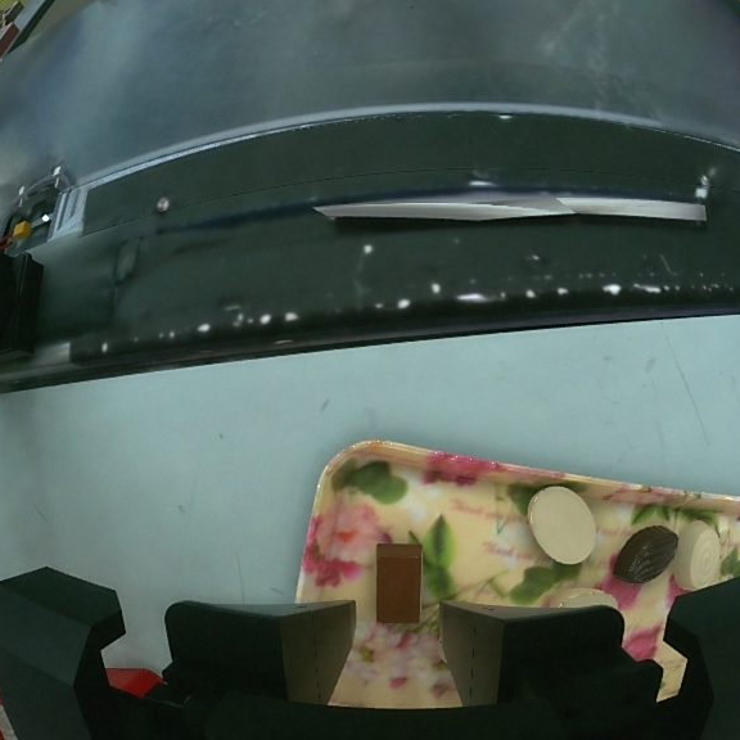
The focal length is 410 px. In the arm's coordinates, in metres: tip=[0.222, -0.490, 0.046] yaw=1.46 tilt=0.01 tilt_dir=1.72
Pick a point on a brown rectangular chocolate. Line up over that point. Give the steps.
Brown rectangular chocolate: pixel (389, 571)
Where the gripper would land: (398, 588)
Offset right in the image ≈ -0.003 m
Offset up in the image ≈ 0.009 m
Image right, in the arm's axes = (cos(yaw), sin(yaw)) = (cos(1.46), sin(1.46)) = (0.111, 0.994)
Image up, in the arm's axes = (-sin(yaw), cos(yaw)) = (-0.994, 0.111)
Move = offset right × image right + offset up × image up = -0.003 × (0.111, 0.994) + 0.009 × (-0.994, 0.111) = (-0.009, -0.002) m
Goal = tip + move = (0.222, -0.490) + (-0.009, -0.002) = (0.213, -0.492) m
Distance to move = √((-0.009)² + (-0.002)²) = 0.009 m
Lined up before moving (within 0.02 m)? 0.009 < 0.02, so yes
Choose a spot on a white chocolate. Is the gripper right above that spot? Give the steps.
White chocolate: pixel (705, 554)
Where the gripper would land: (398, 588)
Offset right in the image ≈ 0.160 m
Offset up in the image ≈ -0.003 m
Image right, in the arm's axes = (cos(yaw), sin(yaw)) = (cos(1.46), sin(1.46)) = (0.111, 0.994)
Image up, in the arm's axes = (-sin(yaw), cos(yaw)) = (-0.994, 0.111)
Move = offset right × image right + offset up × image up = 0.160 × (0.111, 0.994) + (-0.003) × (-0.994, 0.111) = (0.021, 0.159) m
Goal = tip + move = (0.222, -0.490) + (0.021, 0.159) = (0.243, -0.331) m
Distance to move = √(0.021² + 0.159²) = 0.160 m
Lined up (within 0.02 m)? 0.160 ≥ 0.02, so no
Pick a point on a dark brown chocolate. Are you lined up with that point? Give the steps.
Dark brown chocolate: pixel (653, 547)
Where the gripper would land: (398, 588)
Offset right in the image ≈ 0.123 m
Offset up in the image ≈ 0.008 m
Image right, in the arm's axes = (cos(yaw), sin(yaw)) = (cos(1.46), sin(1.46)) = (0.111, 0.994)
Image up, in the arm's axes = (-sin(yaw), cos(yaw)) = (-0.994, 0.111)
Move = offset right × image right + offset up × image up = 0.123 × (0.111, 0.994) + 0.008 × (-0.994, 0.111) = (0.006, 0.123) m
Goal = tip + move = (0.222, -0.490) + (0.006, 0.123) = (0.228, -0.367) m
Distance to move = √(0.006² + 0.123²) = 0.123 m
Lined up (within 0.02 m)? 0.123 ≥ 0.02, so no
